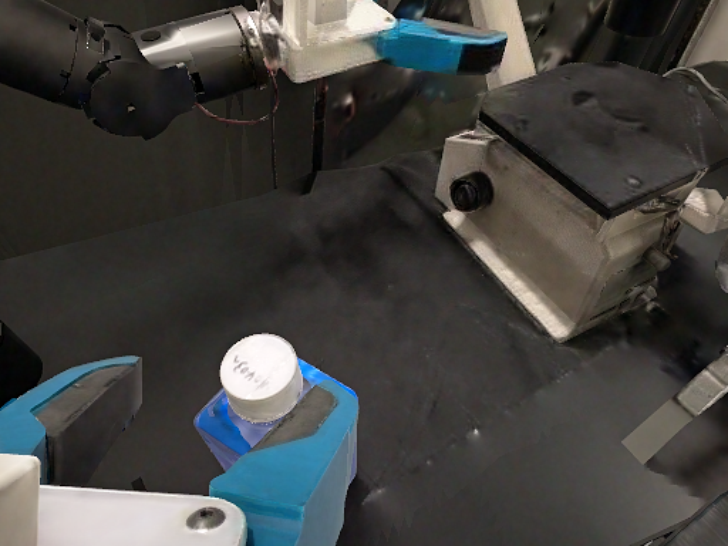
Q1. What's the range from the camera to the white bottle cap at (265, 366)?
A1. The depth is 8.8 inches.

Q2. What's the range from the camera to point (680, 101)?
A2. The depth is 16.8 inches.

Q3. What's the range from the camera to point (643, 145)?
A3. The depth is 14.9 inches.

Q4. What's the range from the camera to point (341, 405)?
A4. The depth is 6.3 inches.

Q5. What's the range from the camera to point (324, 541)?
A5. The depth is 4.6 inches.

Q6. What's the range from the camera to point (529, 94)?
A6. The depth is 17.1 inches.

